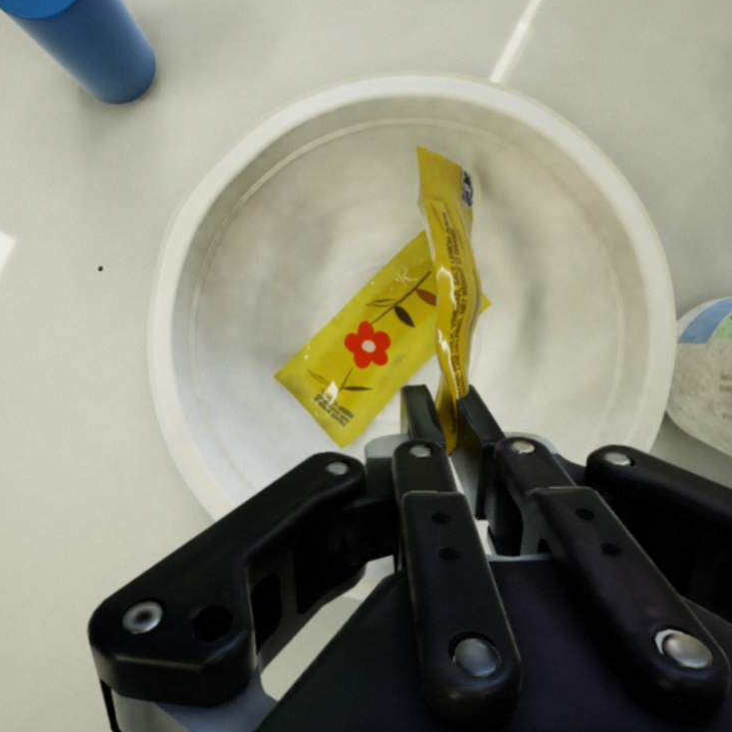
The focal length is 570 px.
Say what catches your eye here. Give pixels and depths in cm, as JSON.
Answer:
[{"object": "yellow packet", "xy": [453, 258], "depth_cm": 15.9}, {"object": "blue cylinder", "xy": [111, 67], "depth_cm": 18.2}]

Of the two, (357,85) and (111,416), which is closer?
(357,85)

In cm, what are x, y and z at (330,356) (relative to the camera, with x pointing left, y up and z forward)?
(1.3, 0.3, 21.3)

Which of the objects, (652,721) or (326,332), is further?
(326,332)

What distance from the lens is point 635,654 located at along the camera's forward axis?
7.0 centimetres

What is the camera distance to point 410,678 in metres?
0.074

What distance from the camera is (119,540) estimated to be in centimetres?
21.9

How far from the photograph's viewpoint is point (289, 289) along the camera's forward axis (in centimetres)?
21.5

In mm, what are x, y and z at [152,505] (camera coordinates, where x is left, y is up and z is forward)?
(82, -53, 219)

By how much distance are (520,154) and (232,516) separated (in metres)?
0.135

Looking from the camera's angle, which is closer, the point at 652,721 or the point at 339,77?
the point at 652,721

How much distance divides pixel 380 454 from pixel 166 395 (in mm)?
68

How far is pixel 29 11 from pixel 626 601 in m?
0.188

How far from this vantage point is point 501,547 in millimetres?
128

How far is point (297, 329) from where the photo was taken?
0.217m

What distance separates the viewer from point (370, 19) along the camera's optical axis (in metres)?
0.211

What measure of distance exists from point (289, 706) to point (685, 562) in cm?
8.8

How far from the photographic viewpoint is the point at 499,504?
127mm
